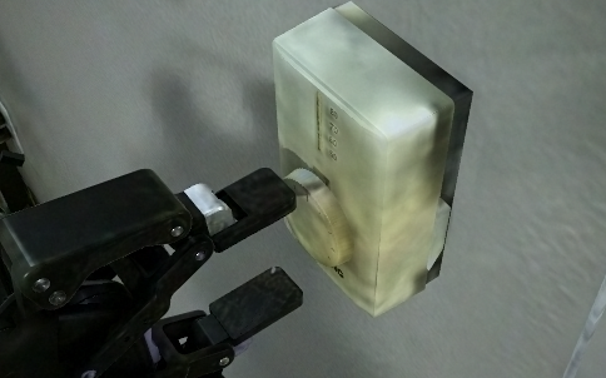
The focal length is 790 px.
**Question:** Depth order question: does the spot at (440, 376) come after the thermostat dial at (319, 207) going away from the camera?
**Answer:** yes

**Question:** What's the range from the camera to the spot at (576, 150) (millimeters)? Number only.
**Answer:** 252

**Question:** Depth estimate for the spot at (361, 314), please. (in millimeters) Number only.
**Answer:** 467

